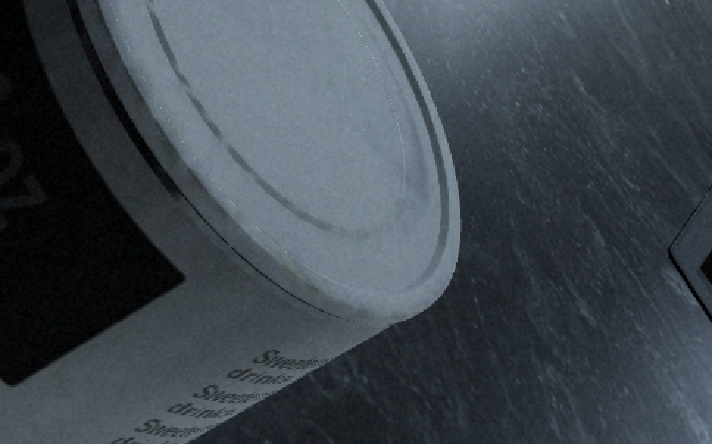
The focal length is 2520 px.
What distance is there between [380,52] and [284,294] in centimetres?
6.0

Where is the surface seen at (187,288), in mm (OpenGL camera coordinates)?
(-21, -8, -309)

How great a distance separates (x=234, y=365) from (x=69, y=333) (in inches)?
0.86

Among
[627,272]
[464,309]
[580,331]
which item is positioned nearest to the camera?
[464,309]

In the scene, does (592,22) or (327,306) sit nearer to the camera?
(327,306)

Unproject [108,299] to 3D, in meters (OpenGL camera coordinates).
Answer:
(-0.031, -0.010, -0.312)

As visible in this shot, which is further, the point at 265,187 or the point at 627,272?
the point at 627,272

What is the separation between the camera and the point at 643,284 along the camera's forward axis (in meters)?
0.88

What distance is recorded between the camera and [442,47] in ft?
2.75

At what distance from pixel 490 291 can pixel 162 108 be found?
481 mm

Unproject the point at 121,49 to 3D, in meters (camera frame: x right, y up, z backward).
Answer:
(-0.028, 0.021, -0.300)

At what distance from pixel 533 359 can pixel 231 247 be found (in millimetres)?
480

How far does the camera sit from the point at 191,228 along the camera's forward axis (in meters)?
0.30

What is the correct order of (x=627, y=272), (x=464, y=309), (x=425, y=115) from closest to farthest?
(x=425, y=115) < (x=464, y=309) < (x=627, y=272)

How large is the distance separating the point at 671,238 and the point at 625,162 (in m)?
0.03

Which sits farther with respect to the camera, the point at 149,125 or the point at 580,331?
the point at 580,331

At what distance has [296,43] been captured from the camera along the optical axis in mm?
339

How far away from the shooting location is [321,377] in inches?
26.37

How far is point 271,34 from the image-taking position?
1.097 ft

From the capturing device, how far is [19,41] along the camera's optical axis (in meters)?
0.31

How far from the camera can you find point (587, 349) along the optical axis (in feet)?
2.67

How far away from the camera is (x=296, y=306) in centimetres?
31.3

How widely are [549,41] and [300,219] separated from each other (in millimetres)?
610
